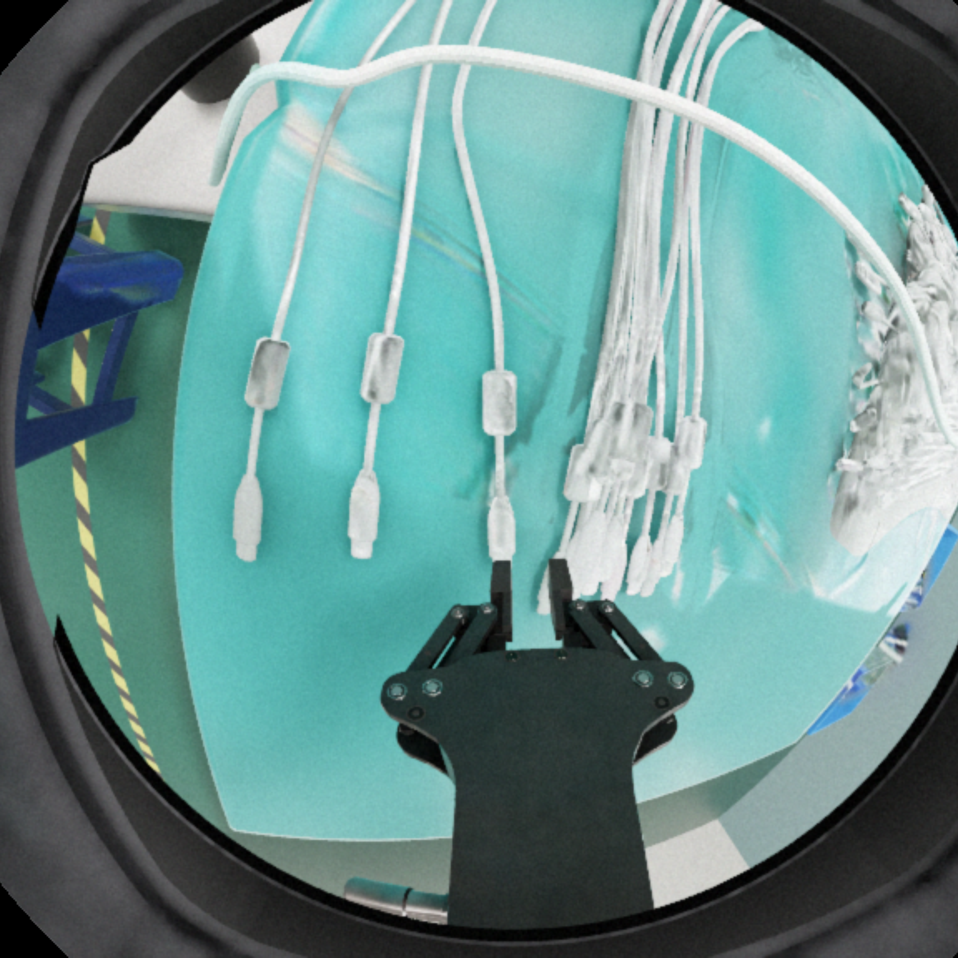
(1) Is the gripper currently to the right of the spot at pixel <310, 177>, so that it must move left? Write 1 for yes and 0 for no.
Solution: 1
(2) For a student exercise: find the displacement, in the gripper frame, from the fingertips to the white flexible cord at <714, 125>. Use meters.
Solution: Right by 0.076 metres, up by 0.188 metres, forward by 0.035 metres
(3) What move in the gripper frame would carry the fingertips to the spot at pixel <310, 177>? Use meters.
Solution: Left by 0.099 metres, up by 0.169 metres, forward by 0.057 metres
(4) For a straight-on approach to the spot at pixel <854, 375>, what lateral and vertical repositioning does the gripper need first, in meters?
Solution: Right by 0.306 metres, up by 0.059 metres
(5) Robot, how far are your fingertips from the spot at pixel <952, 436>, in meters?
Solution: 0.331 metres
